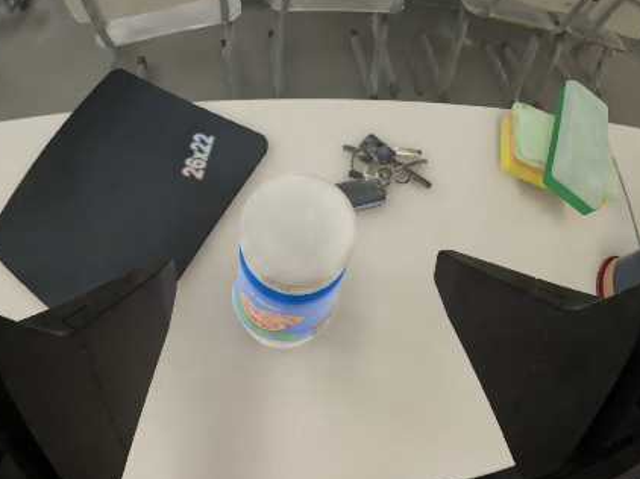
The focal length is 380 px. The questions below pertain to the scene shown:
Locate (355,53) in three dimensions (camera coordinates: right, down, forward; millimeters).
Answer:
(163, -752, 1432)

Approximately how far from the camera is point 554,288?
7.6cm

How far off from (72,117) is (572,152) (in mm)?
542

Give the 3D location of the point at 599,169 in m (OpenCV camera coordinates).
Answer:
(0.296, -0.065, 0.323)

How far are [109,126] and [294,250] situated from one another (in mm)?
342

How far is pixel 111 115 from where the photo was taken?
0.36 meters

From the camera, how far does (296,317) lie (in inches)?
6.84

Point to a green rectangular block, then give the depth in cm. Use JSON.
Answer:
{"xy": [574, 149], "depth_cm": 32.4}

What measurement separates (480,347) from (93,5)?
98.3cm

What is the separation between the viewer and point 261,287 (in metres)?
0.14

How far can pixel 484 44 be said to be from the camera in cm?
155.8

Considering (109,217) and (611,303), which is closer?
(611,303)

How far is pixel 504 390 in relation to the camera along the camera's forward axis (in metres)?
0.08

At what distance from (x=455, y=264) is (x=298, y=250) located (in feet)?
0.16

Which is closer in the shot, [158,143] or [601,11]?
[158,143]

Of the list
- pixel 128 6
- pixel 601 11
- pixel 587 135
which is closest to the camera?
pixel 587 135

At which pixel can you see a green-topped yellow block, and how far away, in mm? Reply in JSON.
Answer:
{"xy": [516, 159], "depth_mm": 374}

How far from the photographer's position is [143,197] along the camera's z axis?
1.101ft

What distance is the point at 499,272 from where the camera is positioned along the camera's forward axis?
0.09 m
